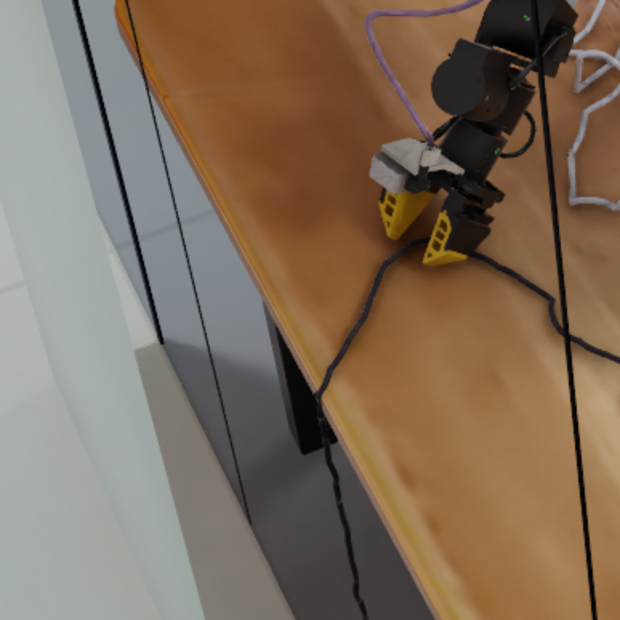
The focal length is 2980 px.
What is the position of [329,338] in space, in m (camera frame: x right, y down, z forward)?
(0.019, 0.028, 2.903)

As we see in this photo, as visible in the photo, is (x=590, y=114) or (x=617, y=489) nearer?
(x=617, y=489)

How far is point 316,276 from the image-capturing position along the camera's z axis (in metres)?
2.959

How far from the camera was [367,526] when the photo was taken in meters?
3.683

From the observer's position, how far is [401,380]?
2856 millimetres

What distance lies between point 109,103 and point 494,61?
1480 millimetres

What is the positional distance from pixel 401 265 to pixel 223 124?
0.939 feet

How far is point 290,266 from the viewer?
117.01 inches

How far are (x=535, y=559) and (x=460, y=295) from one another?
33.2 centimetres

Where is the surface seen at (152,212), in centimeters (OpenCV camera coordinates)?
(-21.5, -13.4, 408.6)

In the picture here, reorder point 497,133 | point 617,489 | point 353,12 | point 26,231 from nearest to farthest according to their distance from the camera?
point 617,489, point 497,133, point 353,12, point 26,231

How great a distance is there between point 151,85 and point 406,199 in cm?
37.2

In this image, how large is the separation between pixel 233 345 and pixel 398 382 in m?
1.068

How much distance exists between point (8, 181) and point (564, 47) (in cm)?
80.3

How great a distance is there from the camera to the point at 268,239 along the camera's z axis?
3000mm

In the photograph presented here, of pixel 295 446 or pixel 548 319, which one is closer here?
pixel 548 319

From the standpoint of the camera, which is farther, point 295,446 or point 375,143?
point 295,446

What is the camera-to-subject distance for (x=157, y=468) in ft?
9.602

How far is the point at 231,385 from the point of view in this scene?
12.672ft

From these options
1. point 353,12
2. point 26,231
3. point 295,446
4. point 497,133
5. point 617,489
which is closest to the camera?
point 617,489

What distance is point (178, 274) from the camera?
4003 mm

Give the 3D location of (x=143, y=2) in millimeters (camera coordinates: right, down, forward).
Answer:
(-182, -337, 3258)

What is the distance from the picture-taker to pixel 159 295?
3982mm
